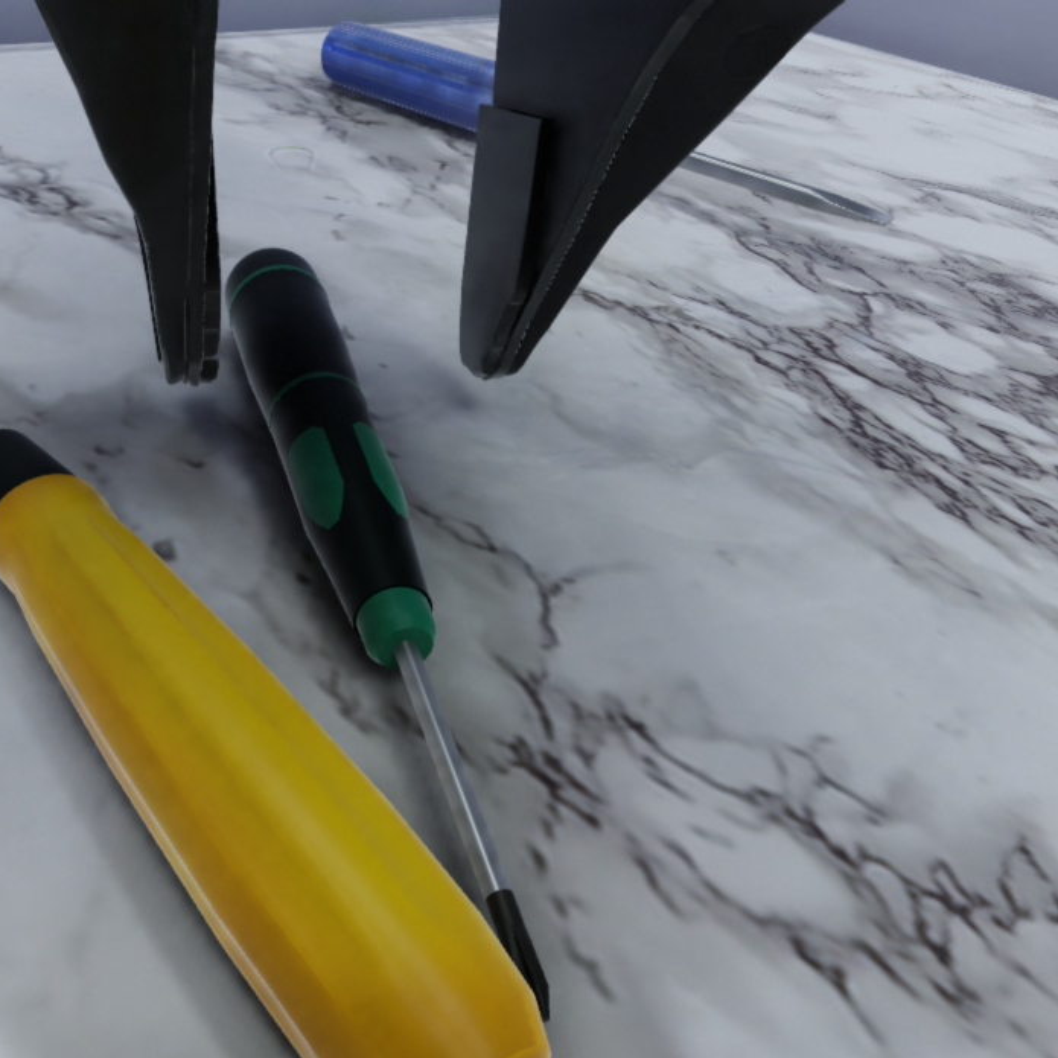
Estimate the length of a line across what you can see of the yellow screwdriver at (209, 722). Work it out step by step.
Physical size ≈ 1.9 cm
Edges: (121, 785), (275, 676)
Apparent size = sqrt((275 - 121)^2 + (785 - 676)^2) = 189 px
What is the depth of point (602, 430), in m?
0.202
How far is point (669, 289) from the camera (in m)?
0.262
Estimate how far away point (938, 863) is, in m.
0.127
